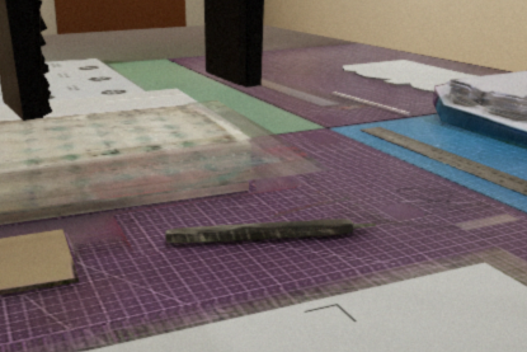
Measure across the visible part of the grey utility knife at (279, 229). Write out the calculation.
Actual span ≈ 14.3 cm
Opposite edges: (165, 236), (375, 224)
Span in the image = √((375 − 165)² + (236 − 224)²) = 210 px
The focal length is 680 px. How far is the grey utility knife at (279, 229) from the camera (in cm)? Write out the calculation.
Depth = focal length × actual span / span in the image = 680 × 14.3 / 210 = 46.3 cm
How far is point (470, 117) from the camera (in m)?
0.709
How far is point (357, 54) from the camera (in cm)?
128.1
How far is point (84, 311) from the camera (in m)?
0.368
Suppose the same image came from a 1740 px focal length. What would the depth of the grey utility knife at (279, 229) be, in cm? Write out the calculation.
Depth = focal length × actual span / span in the image = 1740 × 14.3 / 210 = 118.5 cm
